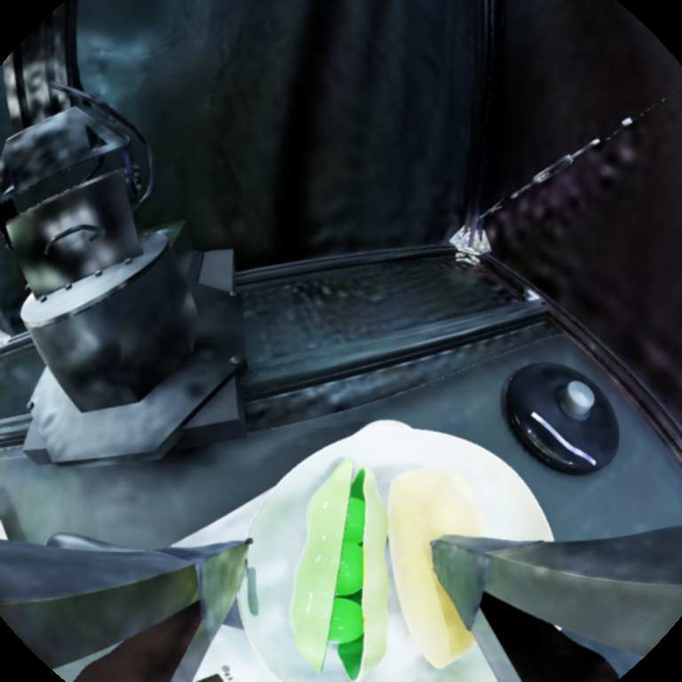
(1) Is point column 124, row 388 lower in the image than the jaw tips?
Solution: No.
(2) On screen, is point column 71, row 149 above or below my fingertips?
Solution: Above.
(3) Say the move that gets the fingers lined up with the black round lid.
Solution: Right 16.3 centimeters, up 1.4 centimeters.
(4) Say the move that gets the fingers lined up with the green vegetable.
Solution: Right 0.2 centimeters, down 1.8 centimeters.
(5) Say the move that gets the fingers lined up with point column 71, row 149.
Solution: Left 14.9 centimeters, up 16.6 centimeters.
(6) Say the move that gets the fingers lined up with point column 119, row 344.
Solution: Left 12.6 centimeters, up 6.2 centimeters.
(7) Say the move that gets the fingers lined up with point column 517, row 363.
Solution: Right 16.0 centimeters, up 5.0 centimeters.
